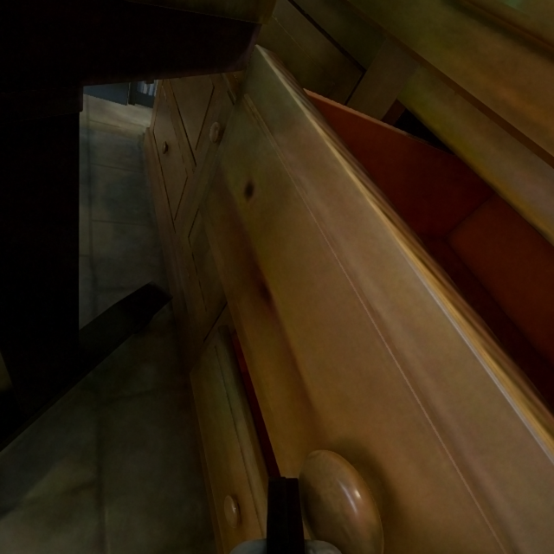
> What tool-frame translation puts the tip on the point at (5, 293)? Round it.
27 cm to the left; 7 cm up; 18 cm forward
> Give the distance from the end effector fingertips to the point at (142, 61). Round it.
~33 cm
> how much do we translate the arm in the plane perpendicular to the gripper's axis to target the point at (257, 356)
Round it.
2 cm to the left; 3 cm up
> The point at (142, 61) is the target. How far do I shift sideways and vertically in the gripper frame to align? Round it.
12 cm to the left; 27 cm up
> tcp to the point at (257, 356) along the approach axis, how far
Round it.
~8 cm
